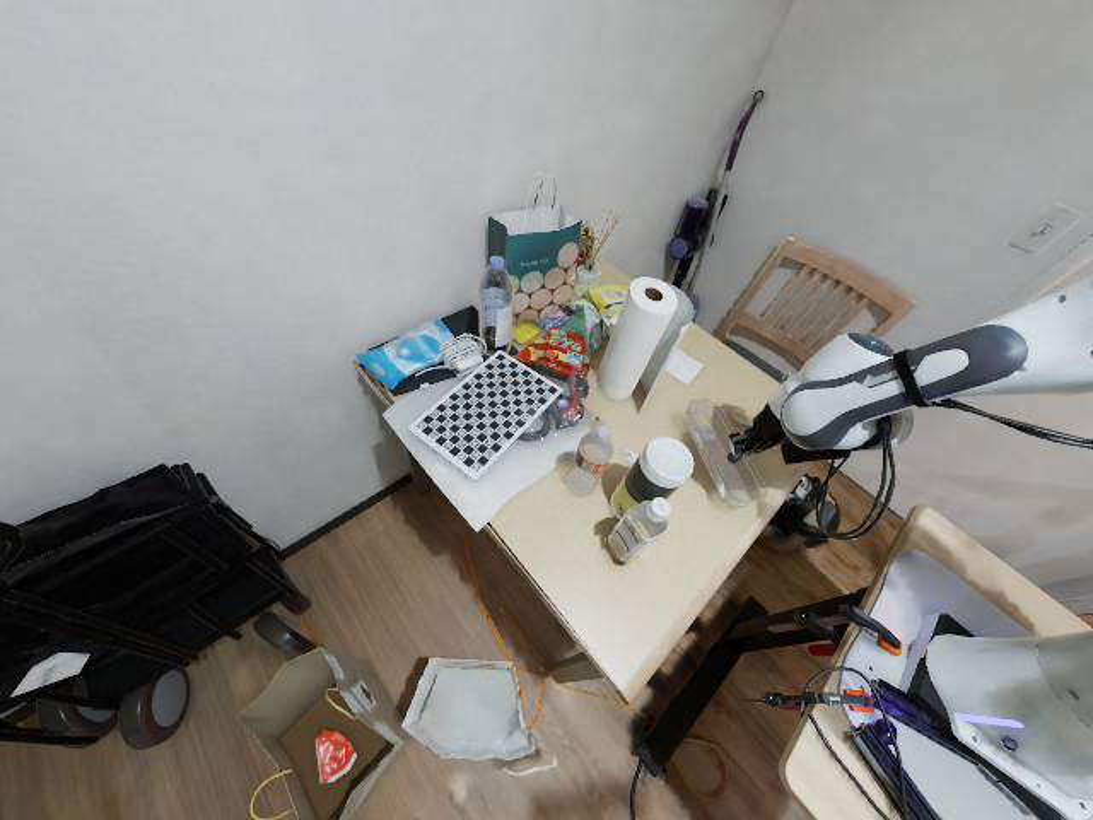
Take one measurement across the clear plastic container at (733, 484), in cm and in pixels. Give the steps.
Actual span ≈ 25.2 cm
Edge pixels: (693, 399), (749, 503)
Span in pixels = √((749 − 693)² + (503 − 399)²) = 118 px
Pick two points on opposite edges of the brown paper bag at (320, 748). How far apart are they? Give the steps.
Actual span ≈ 35.5 cm
Edge pixels: (259, 695), (369, 790)
Span in pixels = √((369 − 259)² + (790 − 695)²) = 145 px
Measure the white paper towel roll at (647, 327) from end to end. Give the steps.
Actual span ≈ 29.6 cm
Edge pixels: (613, 397), (670, 283)
Span in pixels = √((670 − 613)² + (397 − 283)²) = 127 px
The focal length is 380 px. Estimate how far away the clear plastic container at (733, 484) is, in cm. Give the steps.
Depth = focal length × actual span / span in pixels = 380 × 25.2 / 118 = 81.2 cm
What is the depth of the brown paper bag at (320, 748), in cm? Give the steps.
Depth = focal length × actual span / span in pixels = 380 × 35.5 / 145 = 93.0 cm
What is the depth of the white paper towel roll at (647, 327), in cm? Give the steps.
Depth = focal length × actual span / span in pixels = 380 × 29.6 / 127 = 88.6 cm
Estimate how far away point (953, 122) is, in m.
1.045
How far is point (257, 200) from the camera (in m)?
0.616
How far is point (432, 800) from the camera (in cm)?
104.0
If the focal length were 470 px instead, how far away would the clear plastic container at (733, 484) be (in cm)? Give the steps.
Depth = focal length × actual span / span in pixels = 470 × 25.2 / 118 = 100.4 cm
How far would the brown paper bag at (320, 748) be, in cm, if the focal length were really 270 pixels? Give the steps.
Depth = focal length × actual span / span in pixels = 270 × 35.5 / 145 = 66.1 cm
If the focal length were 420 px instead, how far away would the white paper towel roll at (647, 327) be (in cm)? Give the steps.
Depth = focal length × actual span / span in pixels = 420 × 29.6 / 127 = 97.9 cm
